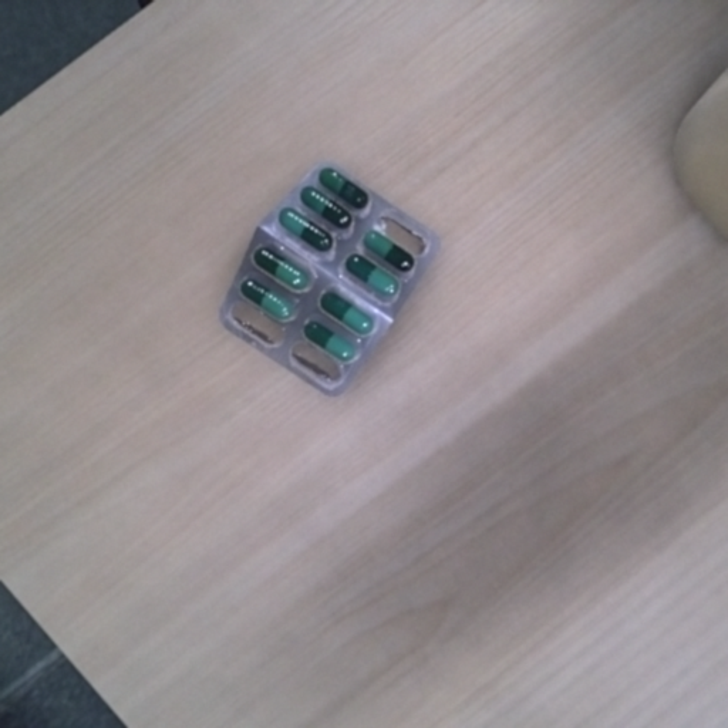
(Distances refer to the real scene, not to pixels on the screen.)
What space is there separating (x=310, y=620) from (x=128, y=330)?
134mm

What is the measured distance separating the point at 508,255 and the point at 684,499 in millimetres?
125

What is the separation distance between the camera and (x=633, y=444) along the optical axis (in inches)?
6.24

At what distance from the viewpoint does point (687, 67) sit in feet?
0.507

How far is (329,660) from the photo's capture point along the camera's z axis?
15.6 cm

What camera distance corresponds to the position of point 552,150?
0.153m

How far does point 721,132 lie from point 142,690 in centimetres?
29.7

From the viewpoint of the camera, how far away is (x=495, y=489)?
157mm

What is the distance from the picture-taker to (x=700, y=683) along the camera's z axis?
0.534ft

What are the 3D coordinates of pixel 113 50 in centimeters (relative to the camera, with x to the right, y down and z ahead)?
(-9.4, -11.7, 14.5)

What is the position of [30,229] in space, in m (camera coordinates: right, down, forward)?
(-0.125, -0.051, 0.146)

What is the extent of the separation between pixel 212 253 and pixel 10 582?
149 millimetres

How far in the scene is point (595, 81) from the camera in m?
0.153

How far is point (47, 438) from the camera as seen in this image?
0.148 meters
